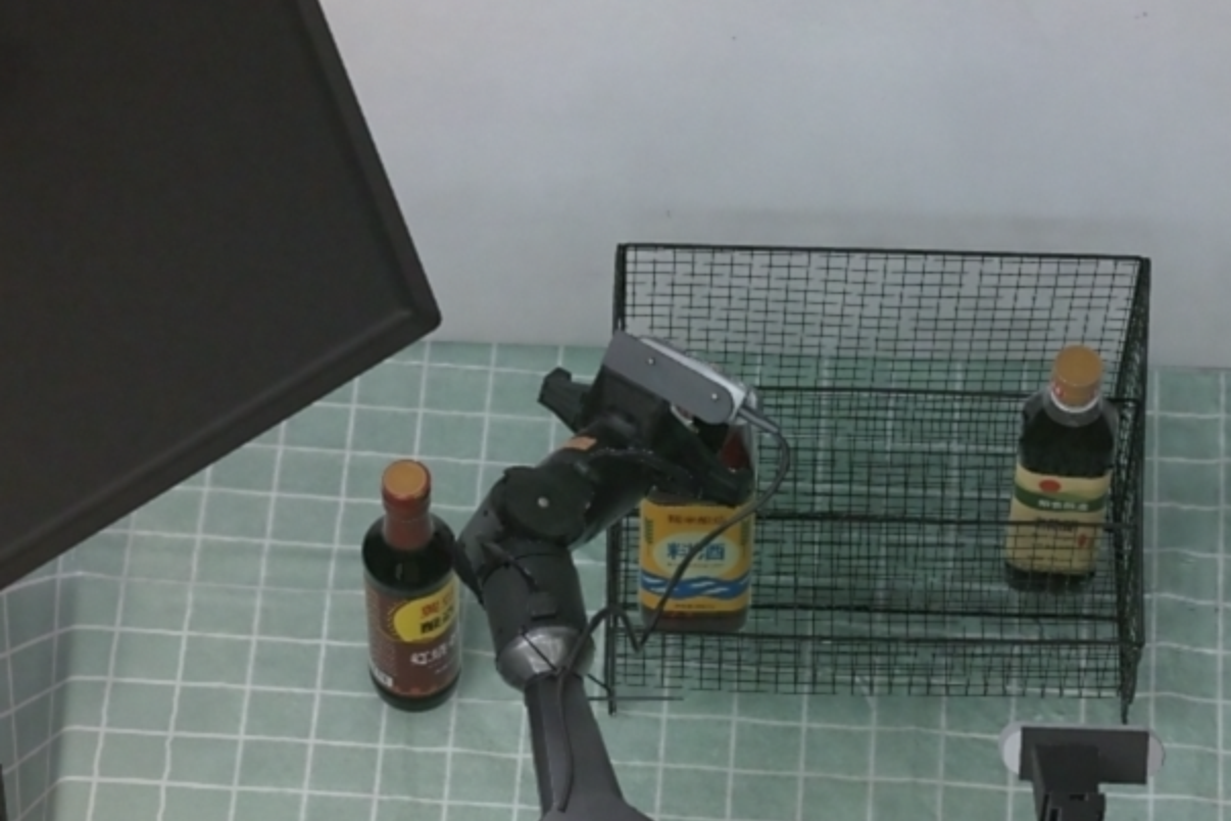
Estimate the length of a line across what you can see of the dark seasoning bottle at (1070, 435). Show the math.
Real size ≈ 6.4 cm
Opposite edges: (1018, 429), (1116, 441)
Size in pixels = √((1116 − 1018)² + (441 − 429)²) = 99 px
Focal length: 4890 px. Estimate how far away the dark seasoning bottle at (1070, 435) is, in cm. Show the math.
Distance = focal length × real size ÷ size in pixels = 4890 × 6.4 ÷ 99 = 316.1 cm
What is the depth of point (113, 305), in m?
2.24
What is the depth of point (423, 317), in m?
2.18
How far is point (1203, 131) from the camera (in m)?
3.26
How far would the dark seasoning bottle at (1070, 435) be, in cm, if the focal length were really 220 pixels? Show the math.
Distance = focal length × real size ÷ size in pixels = 220 × 6.4 ÷ 99 = 14.2 cm
